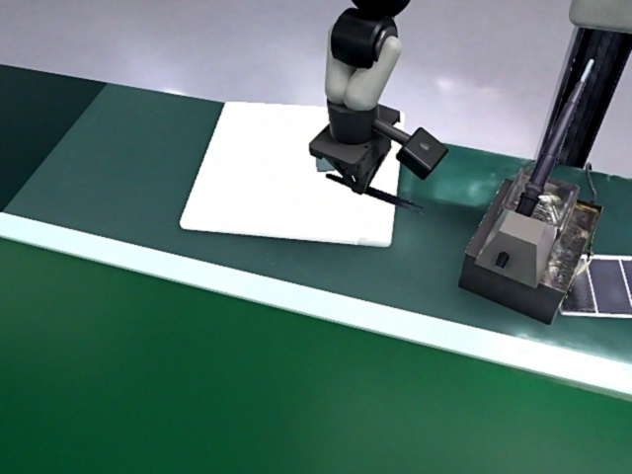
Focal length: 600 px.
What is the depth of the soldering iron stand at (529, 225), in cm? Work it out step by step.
Actual span ≈ 7.6 cm
Edge pixels: (498, 211), (559, 240)
Span in the image = √((559 − 498)² + (240 − 211)²) = 68 px
Depth = focal length × actual span ÷ span in the image = 600 × 7.6 ÷ 68 = 67.1 cm
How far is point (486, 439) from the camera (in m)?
0.656
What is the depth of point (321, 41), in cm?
239.8
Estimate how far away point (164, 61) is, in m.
2.386
